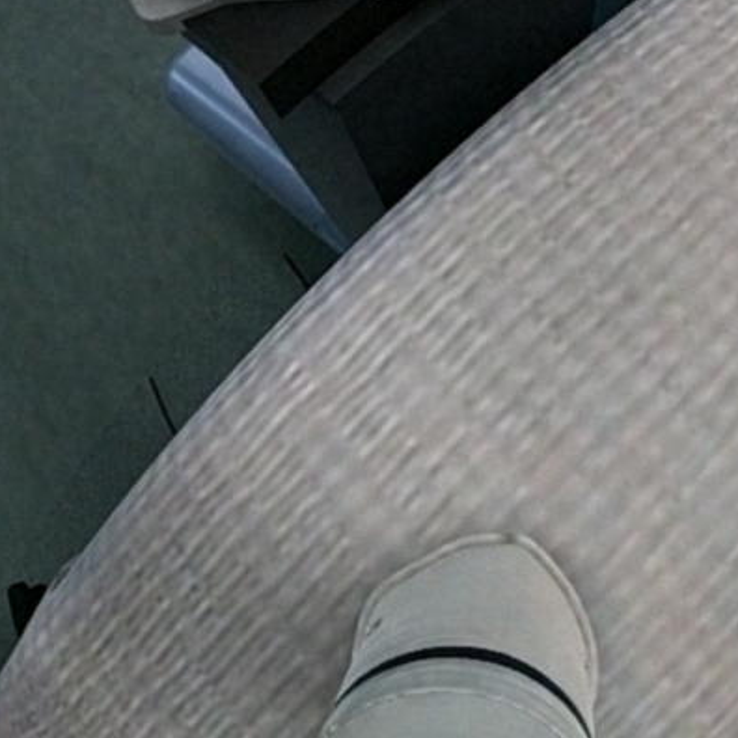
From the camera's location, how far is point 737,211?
6.61 inches

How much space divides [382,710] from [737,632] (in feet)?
0.389

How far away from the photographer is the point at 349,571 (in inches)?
6.98

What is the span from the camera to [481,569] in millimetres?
150

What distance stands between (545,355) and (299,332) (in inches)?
2.79

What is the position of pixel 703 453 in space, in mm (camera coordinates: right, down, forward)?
(91, 23, 161)

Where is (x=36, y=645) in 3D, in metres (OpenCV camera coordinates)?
(-0.123, 0.093, 0.198)

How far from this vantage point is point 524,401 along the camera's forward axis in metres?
0.174

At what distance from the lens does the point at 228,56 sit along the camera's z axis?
0.187 m

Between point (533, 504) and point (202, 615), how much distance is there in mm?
105

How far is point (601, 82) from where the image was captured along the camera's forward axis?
7.17 inches

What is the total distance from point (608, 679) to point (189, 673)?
12.7 cm

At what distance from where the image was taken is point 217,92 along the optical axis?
729 millimetres

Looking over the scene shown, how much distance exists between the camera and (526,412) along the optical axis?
6.81 inches

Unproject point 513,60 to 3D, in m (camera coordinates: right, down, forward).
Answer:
(0.058, -0.137, 0.260)

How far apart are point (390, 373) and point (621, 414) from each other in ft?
0.214

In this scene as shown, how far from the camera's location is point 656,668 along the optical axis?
0.508ft
